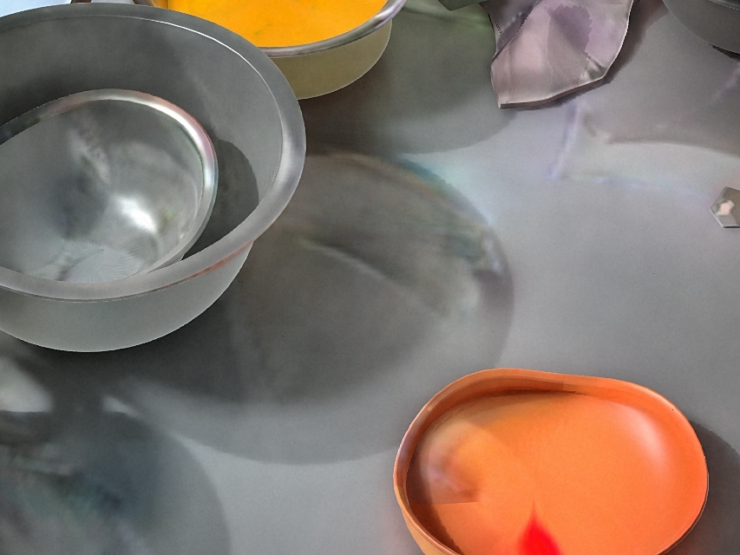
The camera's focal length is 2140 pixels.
est. distance the point at (200, 262) to the point at (652, 60) (metres): 0.4
the small grey scrap @ (733, 205) depth (metres): 1.2
closer one (the point at (652, 60), the point at (244, 507)): point at (244, 507)
range the small grey scrap @ (733, 205) to the point at (189, 143) (metres): 0.3
